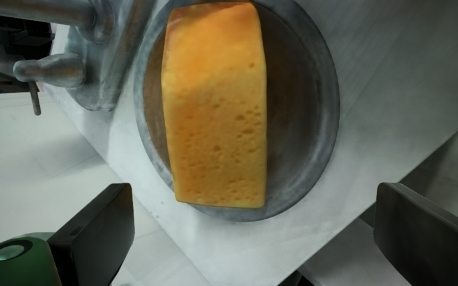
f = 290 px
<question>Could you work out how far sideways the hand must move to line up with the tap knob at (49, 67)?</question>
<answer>Left 0.143 m.</answer>
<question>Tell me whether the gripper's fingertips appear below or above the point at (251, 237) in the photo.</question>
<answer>Above.</answer>
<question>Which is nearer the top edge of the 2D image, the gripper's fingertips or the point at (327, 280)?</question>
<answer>The gripper's fingertips.</answer>
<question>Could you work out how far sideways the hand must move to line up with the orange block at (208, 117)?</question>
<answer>Left 0.019 m.</answer>
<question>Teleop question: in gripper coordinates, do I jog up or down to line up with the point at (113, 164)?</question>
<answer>Down.</answer>
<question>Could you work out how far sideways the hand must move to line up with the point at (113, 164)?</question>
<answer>Left 0.118 m.</answer>
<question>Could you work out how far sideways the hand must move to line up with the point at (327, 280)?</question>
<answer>Right 0.092 m.</answer>
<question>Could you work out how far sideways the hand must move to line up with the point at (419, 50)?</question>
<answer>Right 0.082 m.</answer>
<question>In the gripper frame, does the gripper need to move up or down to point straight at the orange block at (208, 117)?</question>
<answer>Up.</answer>
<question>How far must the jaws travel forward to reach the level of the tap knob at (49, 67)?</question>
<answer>0.123 m.</answer>
